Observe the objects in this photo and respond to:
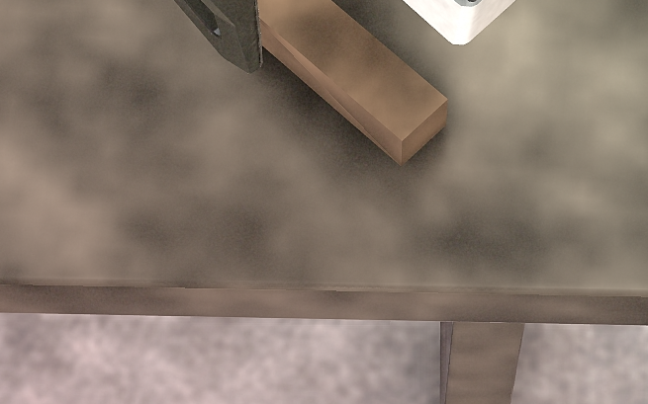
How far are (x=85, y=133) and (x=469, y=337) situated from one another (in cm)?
14.7

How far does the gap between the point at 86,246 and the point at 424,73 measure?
0.119 metres

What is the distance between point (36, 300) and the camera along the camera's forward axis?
2.123 ft

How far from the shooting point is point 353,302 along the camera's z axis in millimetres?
641

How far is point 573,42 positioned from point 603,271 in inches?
3.11

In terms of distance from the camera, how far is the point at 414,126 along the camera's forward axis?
2.088ft

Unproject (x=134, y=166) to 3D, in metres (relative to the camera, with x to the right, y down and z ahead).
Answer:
(-0.058, -0.011, 0.652)

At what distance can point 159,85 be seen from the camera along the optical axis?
2.178 ft

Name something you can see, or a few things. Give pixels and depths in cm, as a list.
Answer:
- wooden block (353, 72): 64.5 cm

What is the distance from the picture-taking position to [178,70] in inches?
26.23

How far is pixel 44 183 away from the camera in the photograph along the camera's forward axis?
2.132 feet

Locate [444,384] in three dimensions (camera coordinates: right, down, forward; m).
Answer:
(0.044, 0.066, 0.768)

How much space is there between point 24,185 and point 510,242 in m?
0.150

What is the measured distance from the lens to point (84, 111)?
0.660 metres

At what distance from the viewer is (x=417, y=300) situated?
2.094 ft
